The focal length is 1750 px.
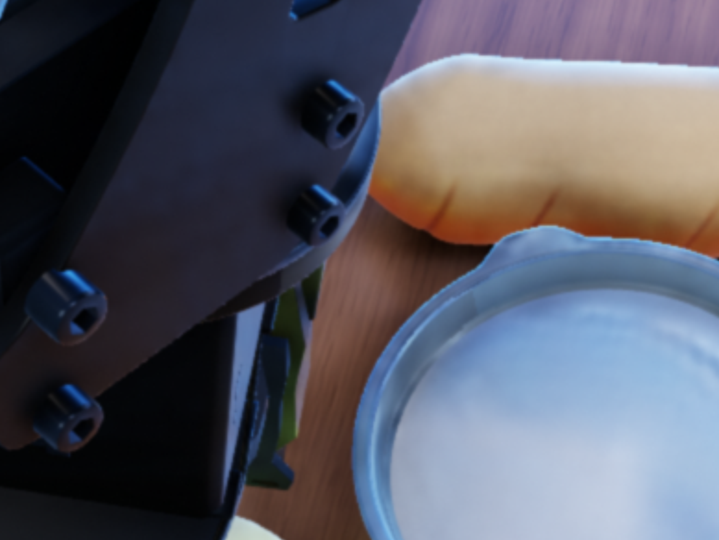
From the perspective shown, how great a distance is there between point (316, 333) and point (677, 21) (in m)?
0.092

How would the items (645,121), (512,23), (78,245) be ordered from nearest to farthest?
(78,245)
(645,121)
(512,23)

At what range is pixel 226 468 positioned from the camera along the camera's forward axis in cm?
16.7

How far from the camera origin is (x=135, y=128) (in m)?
0.099

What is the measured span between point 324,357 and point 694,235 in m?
0.062

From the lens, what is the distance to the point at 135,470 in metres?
0.165

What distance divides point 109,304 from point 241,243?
0.013 meters

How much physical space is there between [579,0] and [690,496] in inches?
4.91

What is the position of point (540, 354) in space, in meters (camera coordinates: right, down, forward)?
(0.026, 0.012, 0.247)

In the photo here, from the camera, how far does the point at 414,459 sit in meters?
0.240

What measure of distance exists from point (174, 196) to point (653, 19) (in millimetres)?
225

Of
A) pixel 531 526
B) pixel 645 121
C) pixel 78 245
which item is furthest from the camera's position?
pixel 645 121

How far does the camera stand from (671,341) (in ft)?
0.804

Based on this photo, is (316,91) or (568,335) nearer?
(316,91)

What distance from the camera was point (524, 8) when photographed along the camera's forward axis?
326 millimetres

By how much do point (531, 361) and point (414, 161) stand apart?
1.74 inches

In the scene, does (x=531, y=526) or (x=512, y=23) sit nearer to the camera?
(x=531, y=526)

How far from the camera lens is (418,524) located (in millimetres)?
233

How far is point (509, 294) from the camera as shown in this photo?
0.252 metres

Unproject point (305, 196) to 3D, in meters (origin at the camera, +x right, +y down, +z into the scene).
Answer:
(-0.004, -0.005, 0.123)

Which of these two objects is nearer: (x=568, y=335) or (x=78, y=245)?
(x=78, y=245)

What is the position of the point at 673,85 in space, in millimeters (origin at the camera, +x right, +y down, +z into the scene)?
(48, -28, 266)

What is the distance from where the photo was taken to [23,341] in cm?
10.5
